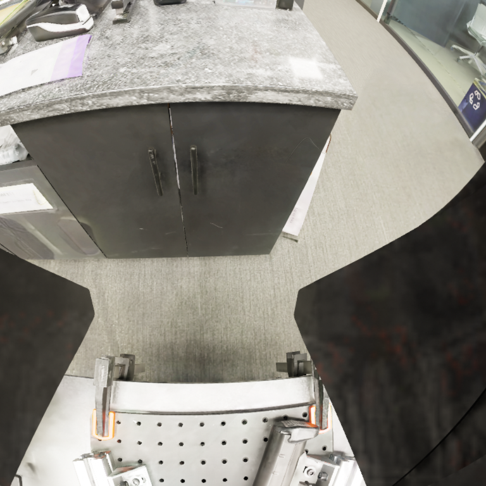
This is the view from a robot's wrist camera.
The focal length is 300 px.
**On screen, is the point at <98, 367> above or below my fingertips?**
Below.

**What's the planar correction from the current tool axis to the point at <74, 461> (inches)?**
Left: 5.6 inches / down: 10.6 inches.

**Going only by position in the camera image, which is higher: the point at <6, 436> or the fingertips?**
The fingertips.

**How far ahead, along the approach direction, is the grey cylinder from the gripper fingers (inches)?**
2.0 inches.

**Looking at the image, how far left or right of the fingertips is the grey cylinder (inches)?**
Right: 4.0 inches.

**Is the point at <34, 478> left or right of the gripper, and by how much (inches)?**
Left: 9.1 inches.

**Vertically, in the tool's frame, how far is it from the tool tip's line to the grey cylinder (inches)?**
Down: 10.3 inches.

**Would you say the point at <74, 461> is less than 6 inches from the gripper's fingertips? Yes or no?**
No.

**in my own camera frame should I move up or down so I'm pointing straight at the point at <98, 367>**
Down.

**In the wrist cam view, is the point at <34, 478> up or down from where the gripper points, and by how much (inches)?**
Down: 13.8 inches.

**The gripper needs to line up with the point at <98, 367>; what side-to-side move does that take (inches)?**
Left: 4.6 inches.

